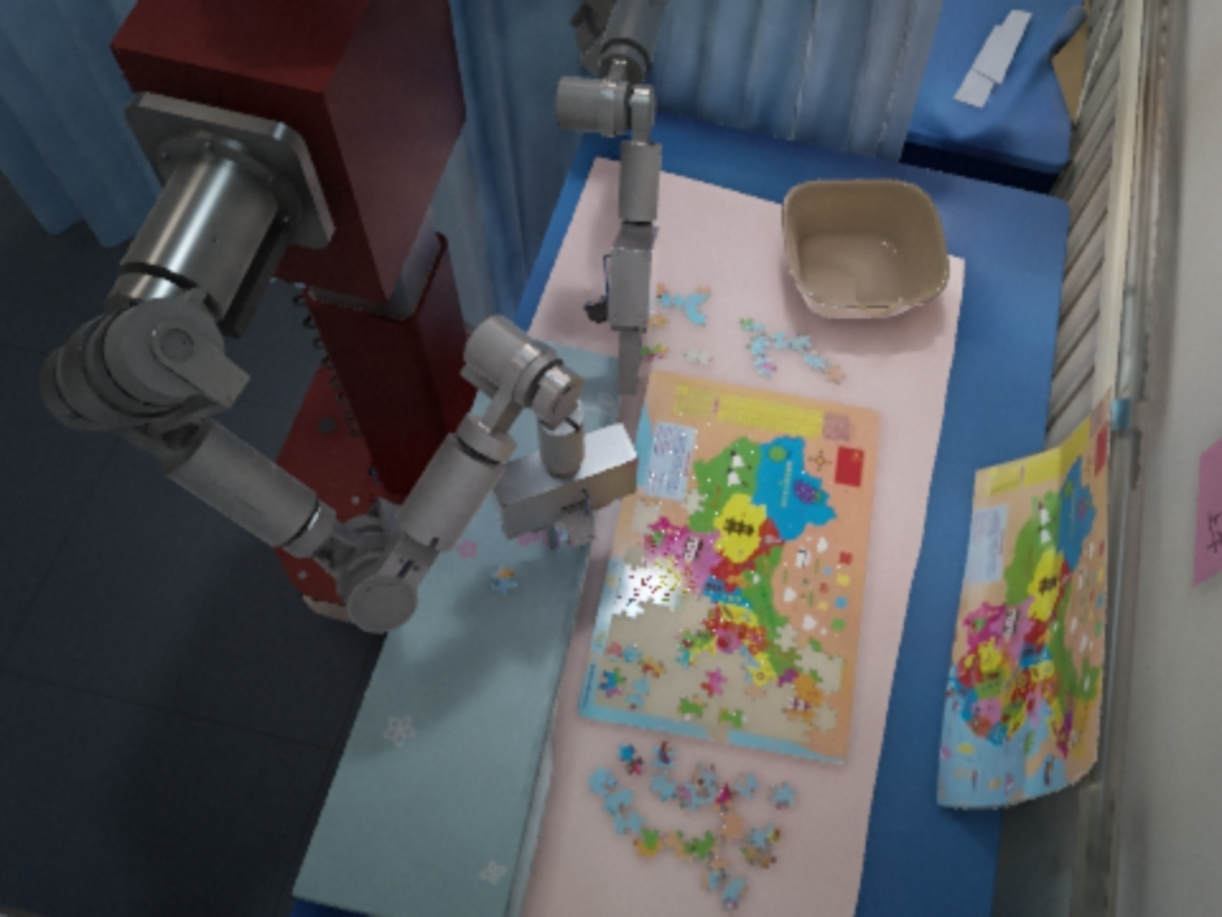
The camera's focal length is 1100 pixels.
Prompt: length the map puzzle board at (731, 500) please
(Unit: cm)
Response: 44 centimeters

Prompt: Test: the map puzzle board at (731, 500) width greater than 20 centimeters? Reply YES or NO.
Response: YES

Prompt: Estimate the camera's range to the beige plastic basin. (Unit: cm)
Response: 151 centimeters

Prompt: What's the actual width of the beige plastic basin (cm)?
Response: 22 centimeters

Prompt: Along the viewing direction, how far away is the white papers at (994, 54) (cm)?
Response: 170 centimeters

